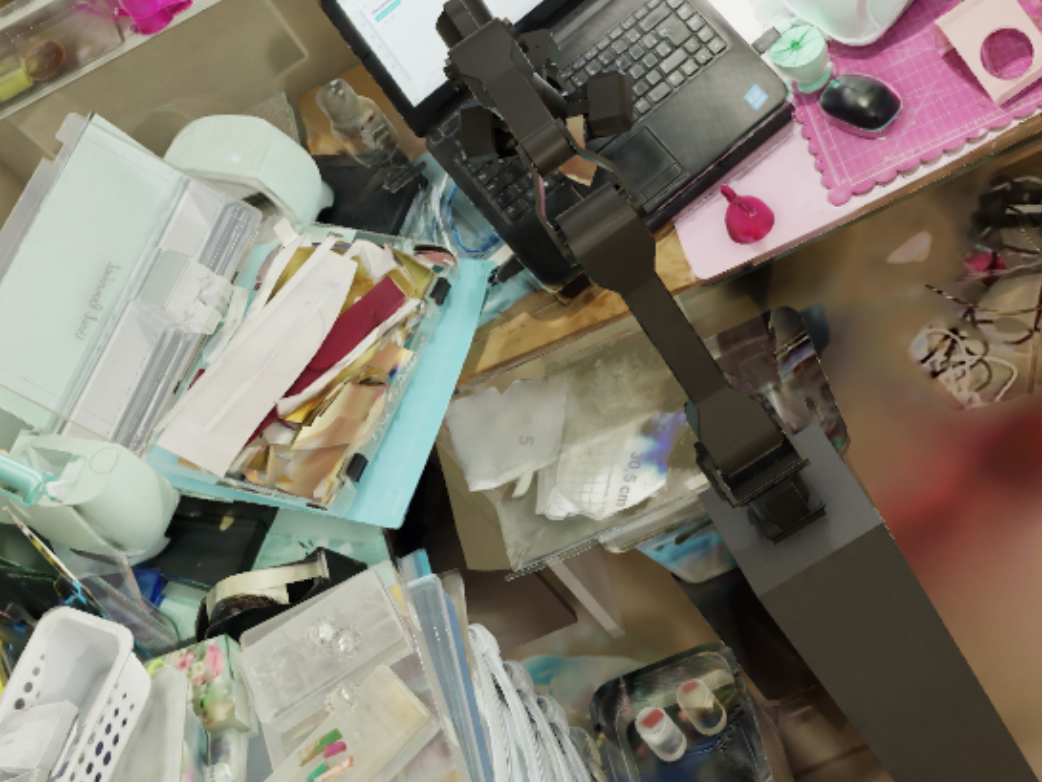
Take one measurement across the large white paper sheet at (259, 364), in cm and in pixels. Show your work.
Actual span ~ 29.4 cm
Opposite edges: (187, 460), (341, 256)
Span in the image = sqrt((341 - 187)**2 + (460 - 256)**2) = 256 px
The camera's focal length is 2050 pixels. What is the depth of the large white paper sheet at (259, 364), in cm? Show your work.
Distance from the camera = focal length * actual span / span in the image = 2050 * 29.4 / 256 = 235.4 cm
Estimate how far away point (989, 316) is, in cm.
288.4
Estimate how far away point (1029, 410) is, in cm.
278.1
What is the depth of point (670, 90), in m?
2.27
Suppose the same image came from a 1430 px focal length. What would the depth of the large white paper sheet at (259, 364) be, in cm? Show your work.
Distance from the camera = focal length * actual span / span in the image = 1430 * 29.4 / 256 = 164.2 cm
